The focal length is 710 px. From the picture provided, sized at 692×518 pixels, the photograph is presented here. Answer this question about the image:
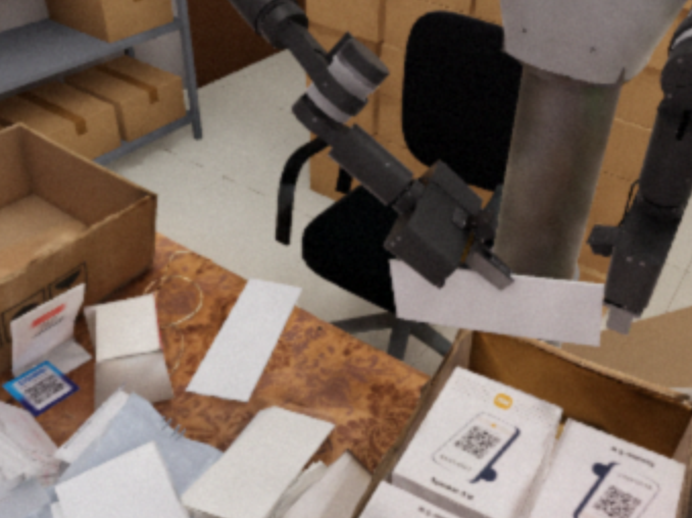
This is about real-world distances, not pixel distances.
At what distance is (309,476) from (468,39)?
1.293 metres

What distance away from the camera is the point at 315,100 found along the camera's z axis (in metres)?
0.753

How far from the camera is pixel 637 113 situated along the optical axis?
6.402ft

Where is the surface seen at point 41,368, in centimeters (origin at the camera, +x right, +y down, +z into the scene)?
(-44.8, 15.9, 115.1)

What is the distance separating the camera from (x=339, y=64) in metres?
0.737

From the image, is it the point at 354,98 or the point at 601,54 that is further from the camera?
the point at 601,54

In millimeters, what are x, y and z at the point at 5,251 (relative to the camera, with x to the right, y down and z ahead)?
(-588, -17, 1336)

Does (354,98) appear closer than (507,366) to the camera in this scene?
Yes

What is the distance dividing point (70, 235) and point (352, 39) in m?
0.826

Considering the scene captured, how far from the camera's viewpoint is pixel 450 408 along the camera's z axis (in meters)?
0.767

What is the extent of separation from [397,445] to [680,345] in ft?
5.980

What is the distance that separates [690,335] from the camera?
7.651 ft

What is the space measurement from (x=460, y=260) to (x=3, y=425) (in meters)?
0.641

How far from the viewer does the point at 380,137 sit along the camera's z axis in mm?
2602

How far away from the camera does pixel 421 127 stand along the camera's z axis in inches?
81.89

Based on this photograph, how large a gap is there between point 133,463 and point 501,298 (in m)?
0.460

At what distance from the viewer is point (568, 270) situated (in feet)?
4.126

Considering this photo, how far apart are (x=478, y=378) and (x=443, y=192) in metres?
0.213

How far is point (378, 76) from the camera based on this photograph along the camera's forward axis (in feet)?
2.422

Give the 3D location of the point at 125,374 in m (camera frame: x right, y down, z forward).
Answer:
(-0.297, 0.155, 1.042)
